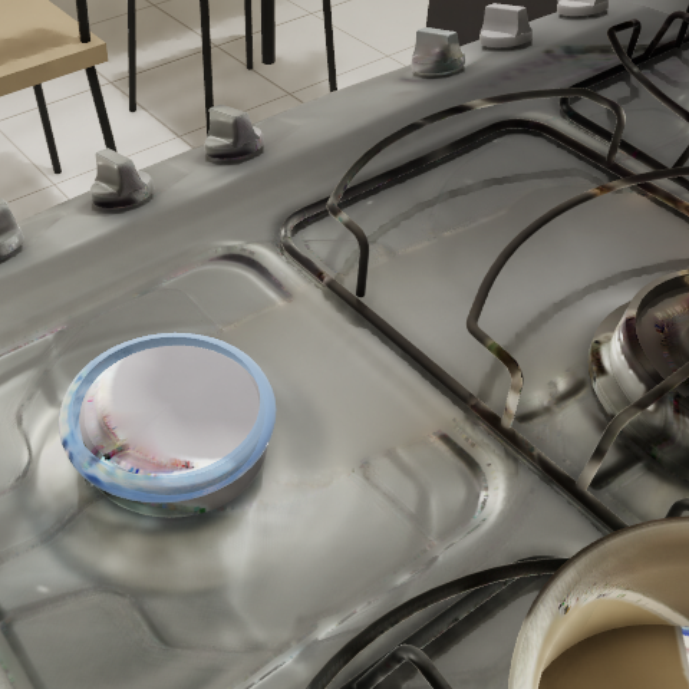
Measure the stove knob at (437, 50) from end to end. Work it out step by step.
True size ≈ 3.2 cm
Endpoints: (437, 28), (437, 73)
Size in the image = 73 − 28 = 45 px
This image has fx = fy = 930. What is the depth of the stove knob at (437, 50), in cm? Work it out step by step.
Depth = focal length × true size ÷ size in the image = 930 × 3.2 ÷ 45 = 66.1 cm
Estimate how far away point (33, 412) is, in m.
0.457
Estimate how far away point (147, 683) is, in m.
0.360
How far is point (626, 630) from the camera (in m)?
0.250
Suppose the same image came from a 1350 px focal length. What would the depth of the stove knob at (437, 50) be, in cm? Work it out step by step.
Depth = focal length × true size ÷ size in the image = 1350 × 3.2 ÷ 45 = 96.0 cm
